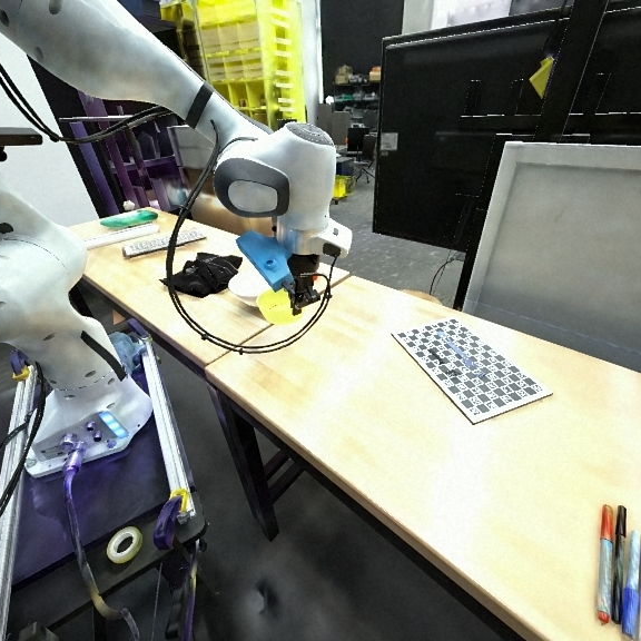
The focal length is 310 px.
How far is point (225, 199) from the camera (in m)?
0.45
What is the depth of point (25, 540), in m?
0.49
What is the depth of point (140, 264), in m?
1.24
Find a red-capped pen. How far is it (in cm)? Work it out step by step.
Location: (607, 600)
Endpoints: (602, 621), (607, 539)
Size in the image = √((607 − 602)² + (621 − 539)²) = 82 px
Real size ≈ 9.9 cm
Distance = focal length × real size ÷ size in the image = 310 × 9.9 ÷ 82 = 37.4 cm
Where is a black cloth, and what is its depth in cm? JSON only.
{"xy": [203, 273], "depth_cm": 101.9}
